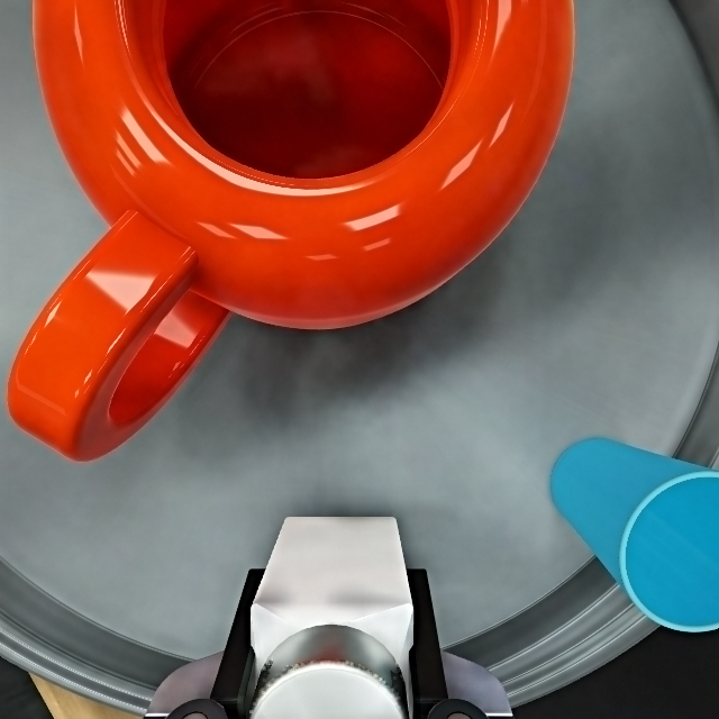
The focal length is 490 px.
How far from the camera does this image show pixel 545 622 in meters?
0.173

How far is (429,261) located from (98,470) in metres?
0.140

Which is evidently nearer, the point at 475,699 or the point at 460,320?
the point at 475,699

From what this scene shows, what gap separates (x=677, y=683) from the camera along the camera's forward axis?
0.998 m

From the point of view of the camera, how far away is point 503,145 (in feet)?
0.265

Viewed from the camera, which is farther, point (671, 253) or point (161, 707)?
point (671, 253)

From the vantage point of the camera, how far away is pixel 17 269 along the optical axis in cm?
16.0

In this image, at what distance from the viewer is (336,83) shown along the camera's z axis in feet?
0.501

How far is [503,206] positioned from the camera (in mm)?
88

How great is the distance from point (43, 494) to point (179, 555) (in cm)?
5.0

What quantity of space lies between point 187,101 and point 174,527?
0.140 metres

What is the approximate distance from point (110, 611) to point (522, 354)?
0.557 ft

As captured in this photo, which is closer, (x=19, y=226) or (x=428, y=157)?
(x=428, y=157)

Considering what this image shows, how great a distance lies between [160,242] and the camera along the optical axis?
0.082 meters

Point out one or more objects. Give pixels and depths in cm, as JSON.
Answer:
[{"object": "blue plastic cup", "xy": [643, 497], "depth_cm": 12.0}]

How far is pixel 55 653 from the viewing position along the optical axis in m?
0.164

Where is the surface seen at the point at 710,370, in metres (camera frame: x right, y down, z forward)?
(0.124, 0.004, 0.172)

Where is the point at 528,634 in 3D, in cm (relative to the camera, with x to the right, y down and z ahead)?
(6.0, 9.7, 17.3)
